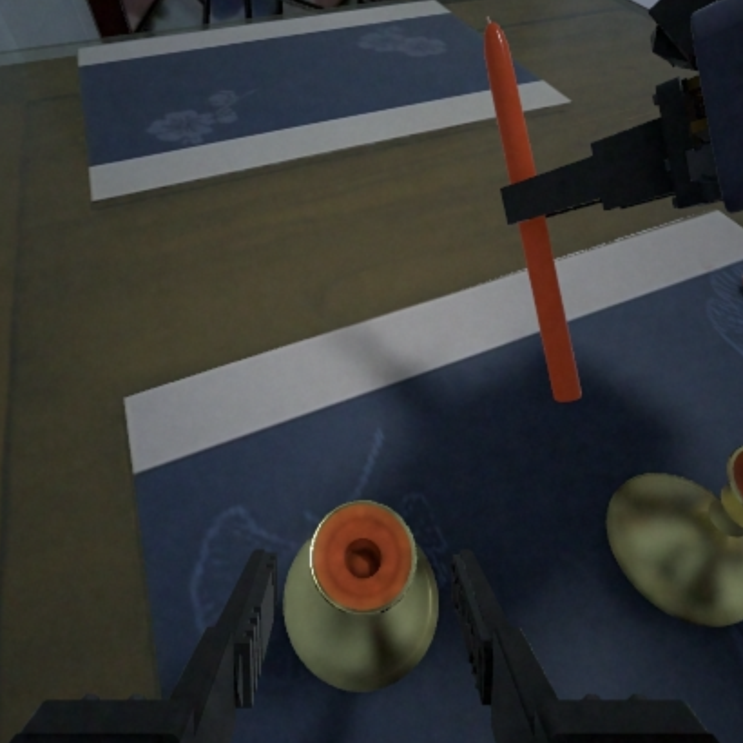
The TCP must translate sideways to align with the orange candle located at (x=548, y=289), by 0.079 m right.
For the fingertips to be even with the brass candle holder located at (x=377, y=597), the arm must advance 0.005 m.
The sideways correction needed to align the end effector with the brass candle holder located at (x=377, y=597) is 0.005 m right.
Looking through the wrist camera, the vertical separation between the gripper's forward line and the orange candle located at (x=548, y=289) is 0.083 m up.
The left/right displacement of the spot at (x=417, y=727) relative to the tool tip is 0.021 m right.
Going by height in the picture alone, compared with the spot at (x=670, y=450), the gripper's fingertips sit lower.
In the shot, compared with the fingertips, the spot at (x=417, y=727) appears lower.
